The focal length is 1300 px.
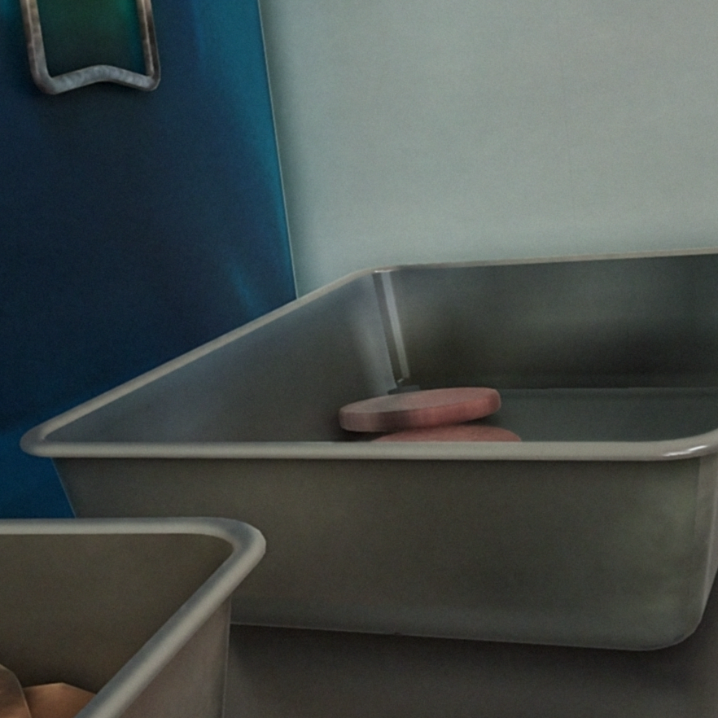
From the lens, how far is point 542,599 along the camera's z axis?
287 millimetres

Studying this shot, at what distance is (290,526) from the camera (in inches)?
12.01

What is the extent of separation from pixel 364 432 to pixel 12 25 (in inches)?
7.74

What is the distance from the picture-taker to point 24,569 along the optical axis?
0.846 ft

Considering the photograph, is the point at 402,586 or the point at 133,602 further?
the point at 402,586

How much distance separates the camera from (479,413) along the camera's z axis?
0.47 meters

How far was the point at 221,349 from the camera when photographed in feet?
1.40

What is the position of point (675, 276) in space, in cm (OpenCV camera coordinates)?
(12.1, -3.2, 49.9)

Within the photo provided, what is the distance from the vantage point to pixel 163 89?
0.48 metres

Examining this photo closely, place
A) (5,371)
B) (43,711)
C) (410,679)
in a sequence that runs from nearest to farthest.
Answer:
(43,711) < (410,679) < (5,371)

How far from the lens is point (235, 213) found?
528 millimetres

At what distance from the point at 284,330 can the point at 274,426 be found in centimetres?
4.0

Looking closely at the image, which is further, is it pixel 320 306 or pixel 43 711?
pixel 320 306

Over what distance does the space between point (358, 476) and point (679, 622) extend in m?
0.08

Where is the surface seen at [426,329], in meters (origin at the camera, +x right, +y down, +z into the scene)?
(0.028, -0.012, 0.544)

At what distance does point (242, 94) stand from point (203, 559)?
32.8cm

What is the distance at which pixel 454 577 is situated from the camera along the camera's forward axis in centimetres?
29.4

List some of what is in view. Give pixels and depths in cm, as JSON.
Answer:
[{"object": "sausage slice", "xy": [404, 416], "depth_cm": 45.9}]
